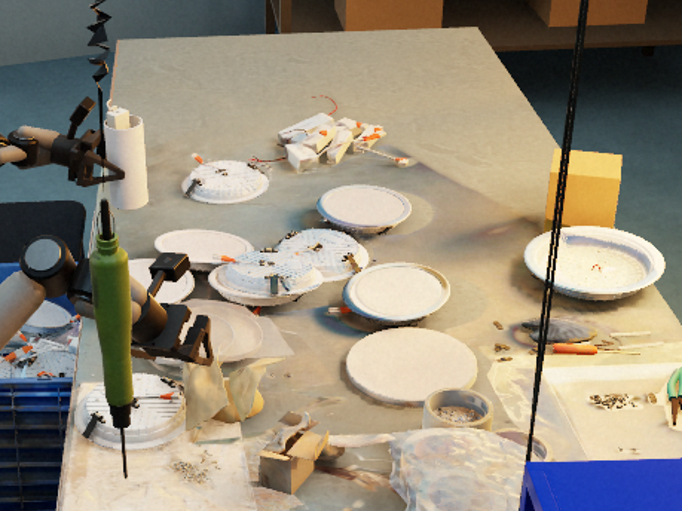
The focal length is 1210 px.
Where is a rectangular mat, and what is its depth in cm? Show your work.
Position in the image: (92, 468)
Opposite edges: (68, 467), (286, 493)
Size in pixels = sqrt((286 - 68)**2 + (493 - 467)**2) = 220 px
Actual size ~ 30.7 cm
Depth = focal length * actual size / size in pixels = 1210 * 30.7 / 220 = 168.8 cm
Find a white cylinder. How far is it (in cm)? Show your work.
Position in the image: (122, 127)
Opposite edges: (122, 108), (129, 209)
Size in pixels = sqrt((129 - 122)**2 + (209 - 108)**2) = 101 px
Actual size ~ 18.5 cm
Depth = focal length * actual size / size in pixels = 1210 * 18.5 / 101 = 221.6 cm
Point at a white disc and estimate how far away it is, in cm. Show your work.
Position in the image: (207, 180)
Opposite edges: (187, 176), (267, 188)
Size in pixels = sqrt((267 - 187)**2 + (188 - 176)**2) = 81 px
Actual size ~ 16.5 cm
Depth = focal length * actual size / size in pixels = 1210 * 16.5 / 81 = 246.5 cm
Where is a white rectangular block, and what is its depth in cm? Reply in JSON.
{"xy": [287, 135], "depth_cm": 262.9}
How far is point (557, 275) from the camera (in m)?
2.088
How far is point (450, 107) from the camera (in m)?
2.806
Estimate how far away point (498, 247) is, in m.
2.214
